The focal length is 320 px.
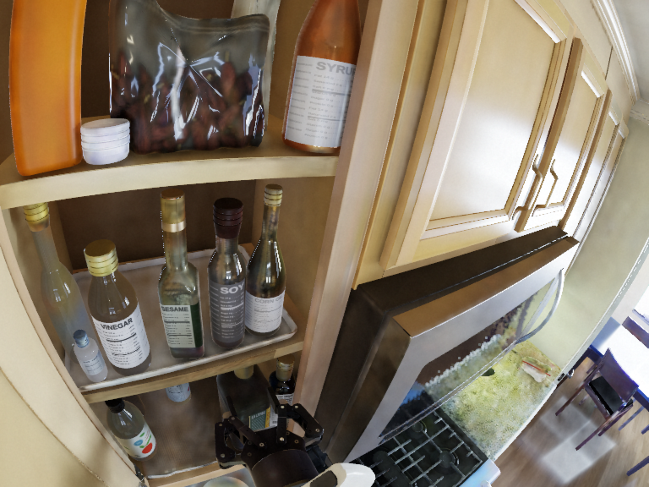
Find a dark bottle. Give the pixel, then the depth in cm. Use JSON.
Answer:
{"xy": [232, 286], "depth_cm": 34.0}

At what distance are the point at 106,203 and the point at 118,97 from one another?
12.16 inches

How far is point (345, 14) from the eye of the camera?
0.790ft

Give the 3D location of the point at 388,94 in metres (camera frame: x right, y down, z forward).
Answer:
(0.058, -0.136, 0.269)

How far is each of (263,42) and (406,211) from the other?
0.714ft

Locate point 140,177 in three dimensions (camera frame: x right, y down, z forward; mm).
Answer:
(-142, -51, 218)

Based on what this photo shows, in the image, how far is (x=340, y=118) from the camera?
29.2 centimetres

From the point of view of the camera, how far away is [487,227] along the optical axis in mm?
460

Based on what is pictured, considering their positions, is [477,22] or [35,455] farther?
[477,22]

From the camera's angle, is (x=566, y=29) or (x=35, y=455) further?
(x=566, y=29)

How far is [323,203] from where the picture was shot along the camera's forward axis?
0.387 m

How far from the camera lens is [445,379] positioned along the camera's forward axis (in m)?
0.512

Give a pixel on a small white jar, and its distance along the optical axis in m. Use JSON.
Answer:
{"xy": [95, 134], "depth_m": 0.186}

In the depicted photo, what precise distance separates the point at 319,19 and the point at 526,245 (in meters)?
0.598

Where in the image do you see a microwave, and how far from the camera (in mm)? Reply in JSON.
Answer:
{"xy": [415, 344], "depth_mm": 338}

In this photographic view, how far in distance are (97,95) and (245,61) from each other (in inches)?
11.40

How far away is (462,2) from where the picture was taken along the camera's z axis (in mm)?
222

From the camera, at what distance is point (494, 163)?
1.313 ft

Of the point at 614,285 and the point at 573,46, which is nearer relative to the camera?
the point at 573,46

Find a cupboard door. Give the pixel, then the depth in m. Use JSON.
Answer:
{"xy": [589, 101], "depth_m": 0.519}

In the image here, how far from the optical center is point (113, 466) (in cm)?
28.6
